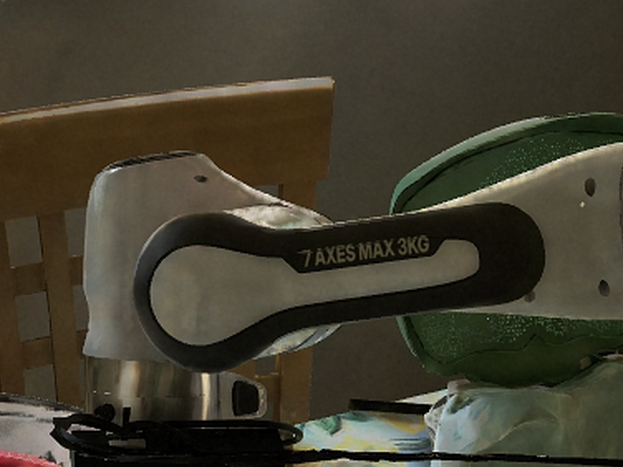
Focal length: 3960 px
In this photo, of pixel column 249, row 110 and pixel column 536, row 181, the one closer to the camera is pixel column 536, row 181.
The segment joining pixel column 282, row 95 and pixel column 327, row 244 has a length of 1.13 m.
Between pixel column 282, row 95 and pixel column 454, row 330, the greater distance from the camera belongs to pixel column 282, row 95.
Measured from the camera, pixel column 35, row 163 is 3.44 m away.
